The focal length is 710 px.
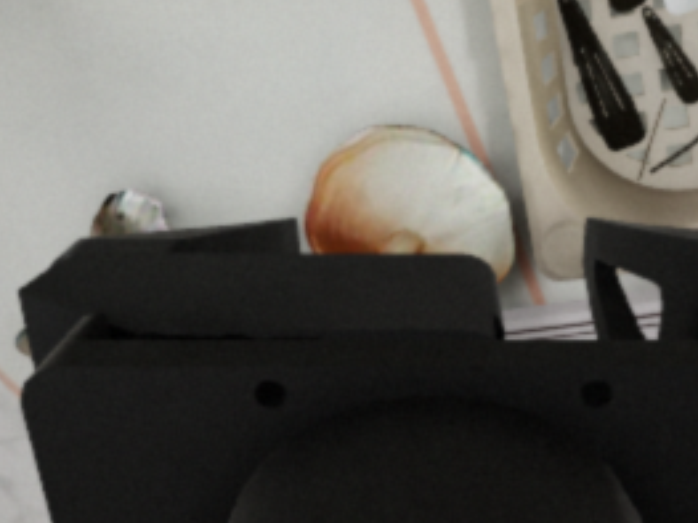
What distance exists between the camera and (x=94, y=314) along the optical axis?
10.4 cm

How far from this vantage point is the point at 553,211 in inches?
8.64

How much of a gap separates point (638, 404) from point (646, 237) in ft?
0.181

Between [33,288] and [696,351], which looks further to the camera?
[33,288]

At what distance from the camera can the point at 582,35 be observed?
22.1 cm

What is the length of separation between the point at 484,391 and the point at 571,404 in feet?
0.036

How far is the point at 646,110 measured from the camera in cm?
23.0

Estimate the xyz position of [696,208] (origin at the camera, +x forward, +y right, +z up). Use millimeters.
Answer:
(232, 121, 18)

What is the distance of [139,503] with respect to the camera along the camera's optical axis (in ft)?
0.335

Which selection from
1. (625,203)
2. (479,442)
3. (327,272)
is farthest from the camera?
(625,203)

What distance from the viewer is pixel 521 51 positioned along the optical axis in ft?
0.650

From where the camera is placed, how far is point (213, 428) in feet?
0.311

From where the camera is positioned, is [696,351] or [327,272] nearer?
[696,351]

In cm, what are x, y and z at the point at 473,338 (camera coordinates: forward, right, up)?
(9.1, 1.6, -1.0)

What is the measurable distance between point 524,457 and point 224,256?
56 mm

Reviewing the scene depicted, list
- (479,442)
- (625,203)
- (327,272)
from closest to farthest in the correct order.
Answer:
(479,442) → (327,272) → (625,203)

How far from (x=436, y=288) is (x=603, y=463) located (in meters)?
0.032

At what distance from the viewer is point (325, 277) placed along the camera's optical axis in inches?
4.29

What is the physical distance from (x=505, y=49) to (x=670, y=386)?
13.9 centimetres

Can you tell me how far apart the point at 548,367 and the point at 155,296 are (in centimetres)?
5.8

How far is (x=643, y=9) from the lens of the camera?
8.39 inches

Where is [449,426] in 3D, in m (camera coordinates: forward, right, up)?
(0.084, 0.012, -0.019)
